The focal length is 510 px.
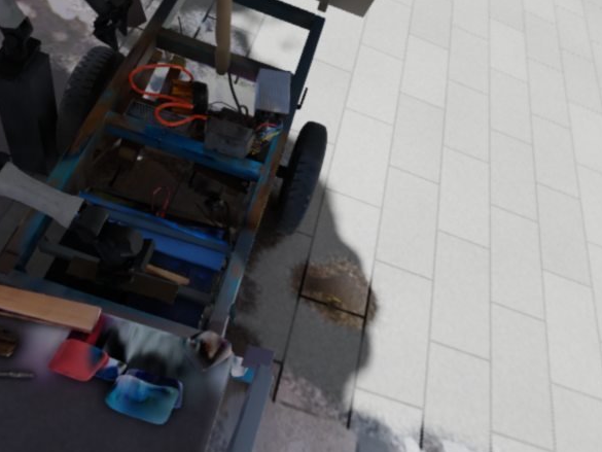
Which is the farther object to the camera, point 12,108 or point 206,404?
point 12,108

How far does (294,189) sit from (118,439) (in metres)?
1.06

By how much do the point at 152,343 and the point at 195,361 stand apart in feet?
0.39

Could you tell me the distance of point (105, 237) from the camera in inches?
47.27

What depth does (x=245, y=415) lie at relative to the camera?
1.04 meters

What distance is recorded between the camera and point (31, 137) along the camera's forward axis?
1.88 m

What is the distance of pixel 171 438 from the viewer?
1091 millimetres

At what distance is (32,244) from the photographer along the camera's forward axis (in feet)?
4.69

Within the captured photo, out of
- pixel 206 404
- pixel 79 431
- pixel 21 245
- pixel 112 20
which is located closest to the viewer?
pixel 79 431

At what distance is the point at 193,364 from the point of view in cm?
118.3

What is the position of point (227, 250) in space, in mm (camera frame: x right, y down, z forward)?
(-234, 79, 1607)

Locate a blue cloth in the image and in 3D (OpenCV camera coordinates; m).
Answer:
[132,396], at (-0.362, 0.366, 1.074)

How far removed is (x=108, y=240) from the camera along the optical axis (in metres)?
1.20

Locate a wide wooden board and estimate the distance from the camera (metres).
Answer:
(36, 309), 1.138 metres

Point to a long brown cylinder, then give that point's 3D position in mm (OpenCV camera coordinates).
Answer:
[221, 23], at (-274, -696, 1733)

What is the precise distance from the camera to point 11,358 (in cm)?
109.1

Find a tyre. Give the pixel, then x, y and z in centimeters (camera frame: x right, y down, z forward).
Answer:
(304,164), at (1.0, -22.8, 187.0)

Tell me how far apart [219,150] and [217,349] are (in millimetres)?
784

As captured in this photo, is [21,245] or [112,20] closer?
[21,245]

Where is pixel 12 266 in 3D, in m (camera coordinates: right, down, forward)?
(-0.777, 0.108, 1.348)

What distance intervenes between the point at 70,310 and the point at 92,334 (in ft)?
0.24
